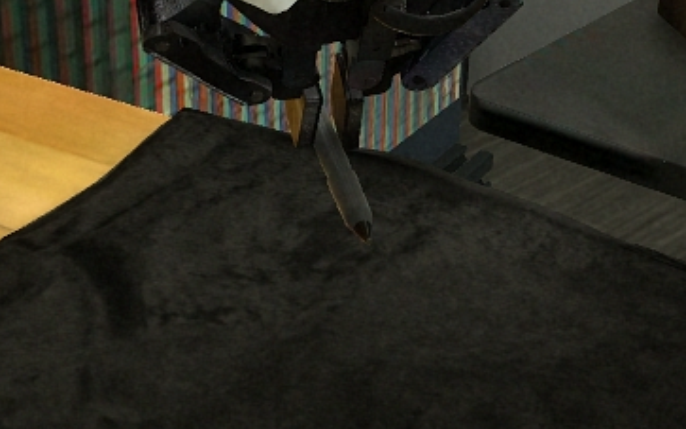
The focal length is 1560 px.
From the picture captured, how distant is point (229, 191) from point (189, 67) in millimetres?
238

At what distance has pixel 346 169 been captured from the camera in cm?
56.9

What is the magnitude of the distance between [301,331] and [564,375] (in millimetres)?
111

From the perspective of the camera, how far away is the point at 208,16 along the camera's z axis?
1.697 ft

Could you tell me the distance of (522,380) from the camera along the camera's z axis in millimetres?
630

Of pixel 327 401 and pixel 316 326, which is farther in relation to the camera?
pixel 316 326

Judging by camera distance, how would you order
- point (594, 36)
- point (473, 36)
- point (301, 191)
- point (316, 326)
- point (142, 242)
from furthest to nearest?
point (594, 36) > point (301, 191) > point (142, 242) > point (316, 326) > point (473, 36)

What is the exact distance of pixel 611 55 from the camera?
0.925 metres

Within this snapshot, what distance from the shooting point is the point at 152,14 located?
1.700ft

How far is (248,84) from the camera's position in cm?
54.0

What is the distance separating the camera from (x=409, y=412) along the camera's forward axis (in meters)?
0.608

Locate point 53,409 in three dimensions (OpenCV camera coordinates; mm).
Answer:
(-110, 74, 600)

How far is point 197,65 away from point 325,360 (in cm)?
16.3

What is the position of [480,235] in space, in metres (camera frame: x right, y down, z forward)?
(0.065, 0.010, 0.730)

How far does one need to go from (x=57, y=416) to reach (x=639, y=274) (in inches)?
10.69

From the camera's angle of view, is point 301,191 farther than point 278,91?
Yes

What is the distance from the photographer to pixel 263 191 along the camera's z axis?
0.763 m
